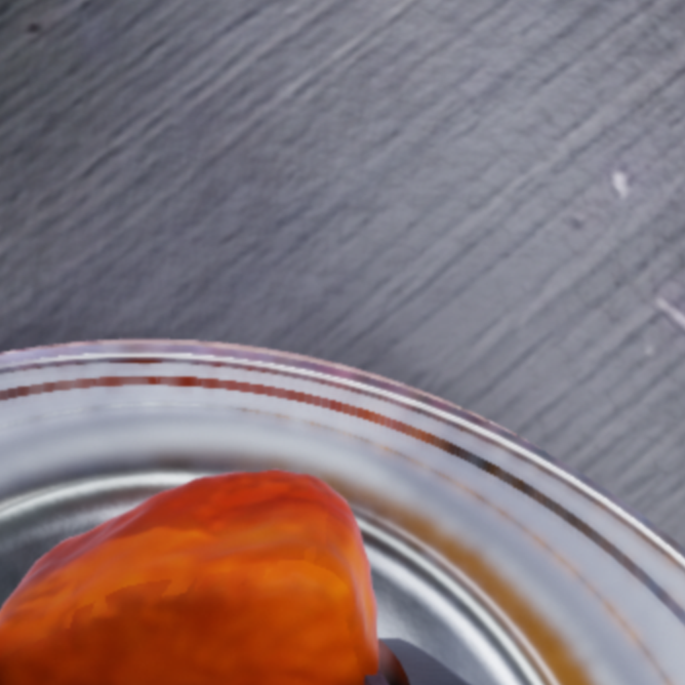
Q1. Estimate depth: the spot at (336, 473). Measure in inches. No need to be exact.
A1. 6 inches

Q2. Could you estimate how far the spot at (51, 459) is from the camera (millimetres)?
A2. 144 millimetres

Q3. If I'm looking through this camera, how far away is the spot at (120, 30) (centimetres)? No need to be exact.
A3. 16 centimetres

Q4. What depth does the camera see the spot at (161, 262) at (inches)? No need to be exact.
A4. 6 inches

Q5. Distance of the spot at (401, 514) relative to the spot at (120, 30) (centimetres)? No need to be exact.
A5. 8 centimetres

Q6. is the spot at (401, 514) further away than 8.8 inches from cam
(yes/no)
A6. no

